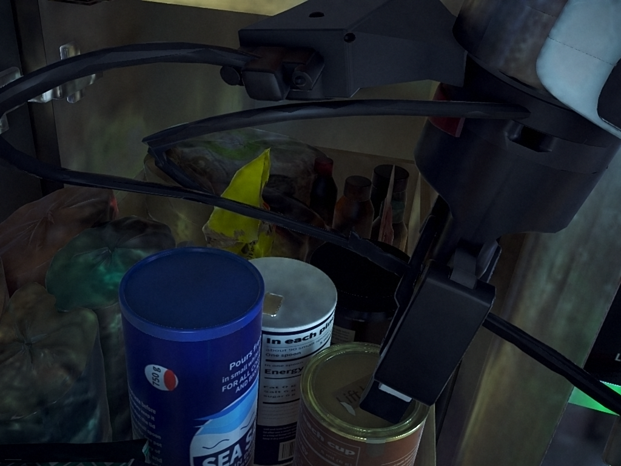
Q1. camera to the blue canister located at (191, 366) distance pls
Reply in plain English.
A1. From the lens, the blue canister located at (191, 366) is about 0.283 metres away.

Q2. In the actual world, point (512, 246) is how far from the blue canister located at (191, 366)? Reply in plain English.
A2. The distance from point (512, 246) to the blue canister located at (191, 366) is 0.223 metres.

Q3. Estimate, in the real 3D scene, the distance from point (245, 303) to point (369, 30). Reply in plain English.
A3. A string stretched from point (245, 303) to point (369, 30) would measure 0.158 metres.

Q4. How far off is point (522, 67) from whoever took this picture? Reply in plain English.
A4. Looking through the camera, point (522, 67) is about 0.197 metres away.

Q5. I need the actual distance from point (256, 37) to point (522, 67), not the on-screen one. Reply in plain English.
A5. As the crow flies, point (256, 37) to point (522, 67) is 0.090 metres.

